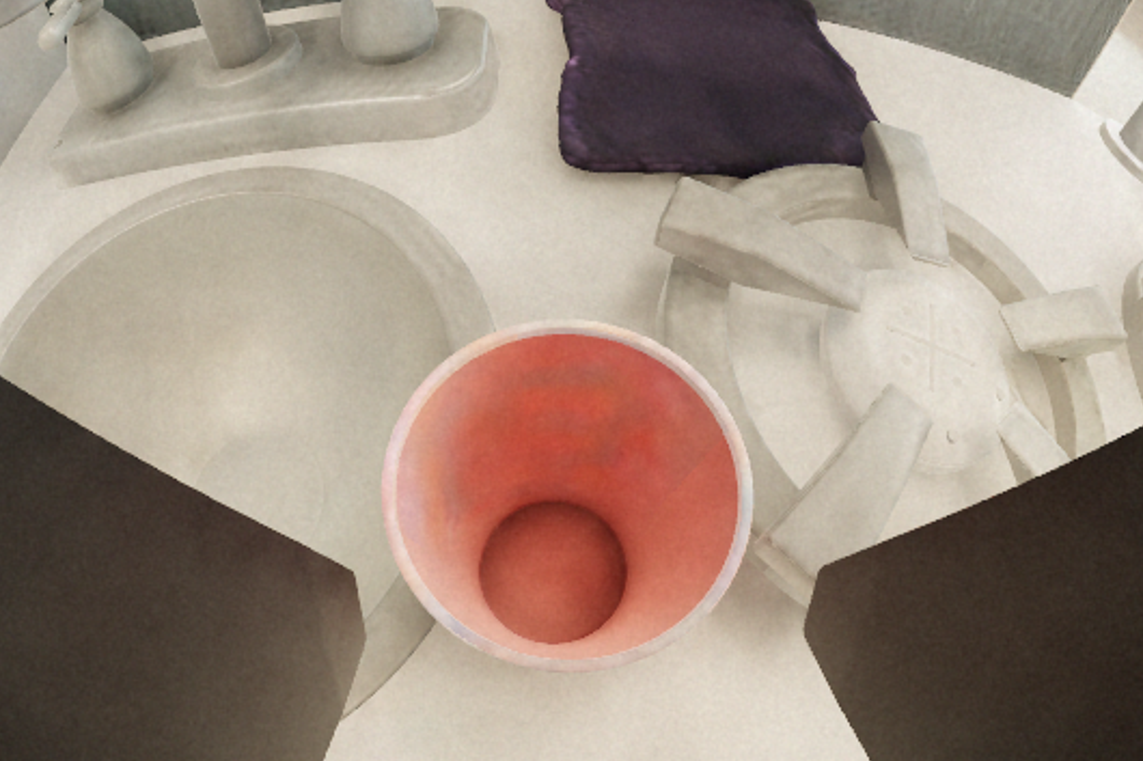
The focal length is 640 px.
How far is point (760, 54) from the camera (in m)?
0.175
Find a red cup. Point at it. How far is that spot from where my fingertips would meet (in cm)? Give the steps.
Where the fingertips would meet: at (592, 605), depth ~ 8.1 cm
Red cup: at (591, 458), depth ~ 10.7 cm
Forward = object depth - fingertip depth = 10.7 - 8.1 = 2.6 cm
Right of the fingertips ~ 0.2 cm
Down from the fingertips ~ -1.9 cm
Distance = sqrt(forward**2 + right**2 + down**2) = sqrt(2.6**2 + 0.2**2 + (-1.9)**2) = 3.2 cm
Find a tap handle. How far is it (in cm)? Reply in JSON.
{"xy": [408, 16], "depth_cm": 14.7}
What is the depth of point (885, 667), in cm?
6.0
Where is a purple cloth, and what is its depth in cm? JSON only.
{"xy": [669, 100], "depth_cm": 16.4}
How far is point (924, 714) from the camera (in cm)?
5.2
